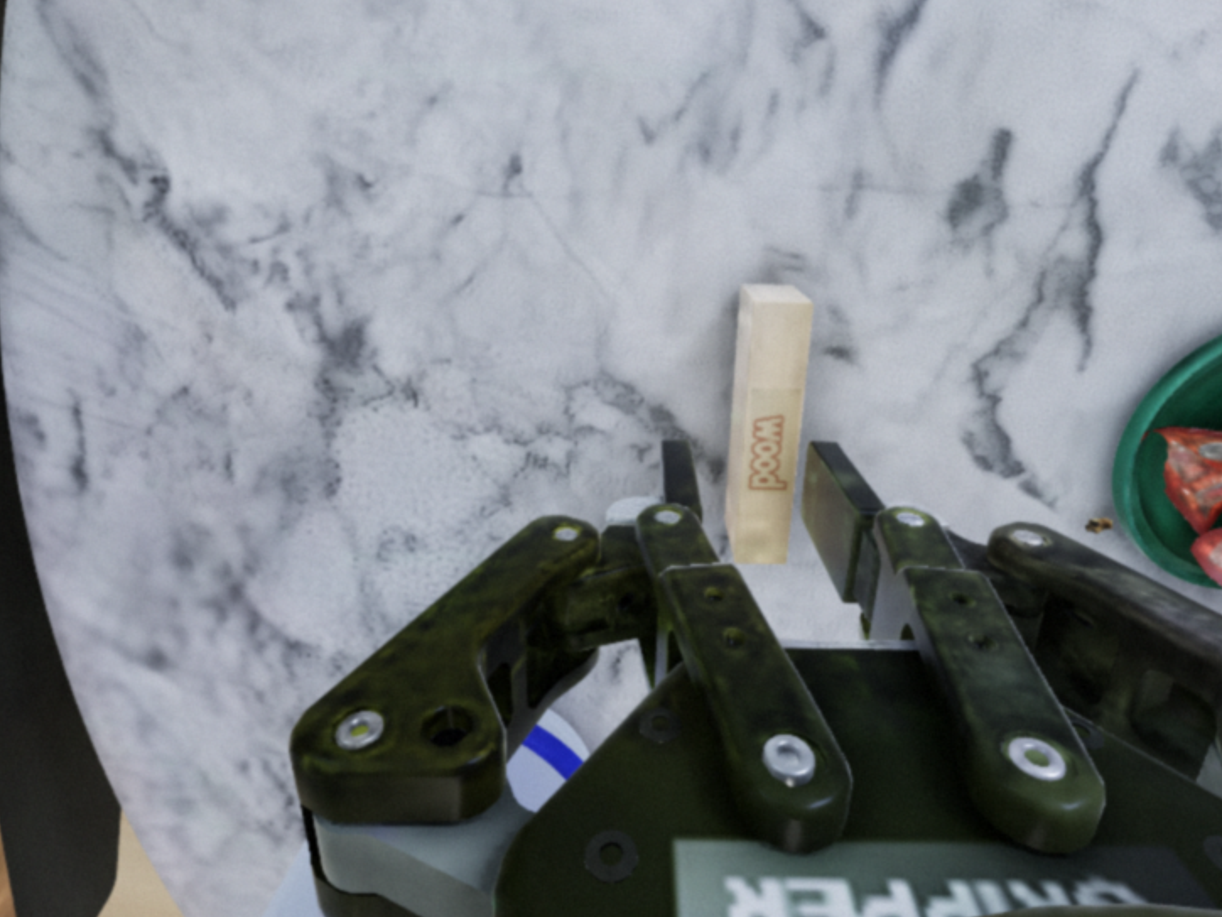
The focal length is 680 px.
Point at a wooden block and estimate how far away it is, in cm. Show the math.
Pixel: (763, 519)
Edge pixels: (758, 563), (777, 285)
Apparent size = sqrt((777 - 758)**2 + (563 - 285)**2) = 279 px
Actual size ~ 7.7 cm
Depth = focal length * actual size / apparent size = 680 * 7.7 / 279 = 18.8 cm
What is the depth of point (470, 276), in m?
0.191
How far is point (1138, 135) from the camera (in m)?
0.177
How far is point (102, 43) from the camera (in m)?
0.173
